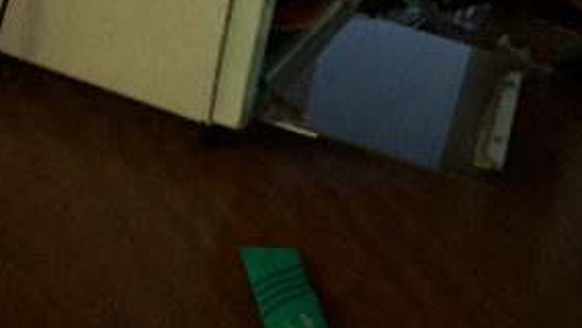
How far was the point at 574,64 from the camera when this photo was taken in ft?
2.787

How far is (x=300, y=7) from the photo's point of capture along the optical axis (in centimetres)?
57.5

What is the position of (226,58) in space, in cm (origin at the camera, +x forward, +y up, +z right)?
(52.9, 6.5, -3.9)

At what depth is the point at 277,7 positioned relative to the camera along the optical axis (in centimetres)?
57.1

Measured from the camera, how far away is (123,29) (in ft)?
1.771

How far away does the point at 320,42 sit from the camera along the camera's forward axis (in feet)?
2.337

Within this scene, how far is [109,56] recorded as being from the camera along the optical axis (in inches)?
21.75

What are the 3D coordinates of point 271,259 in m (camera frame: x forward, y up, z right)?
(0.475, -0.053, -0.011)

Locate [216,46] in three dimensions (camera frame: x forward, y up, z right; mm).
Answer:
(525, 72, -45)

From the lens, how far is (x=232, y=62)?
20.84 inches

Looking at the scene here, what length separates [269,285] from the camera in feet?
1.474

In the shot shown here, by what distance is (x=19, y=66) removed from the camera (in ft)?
1.978
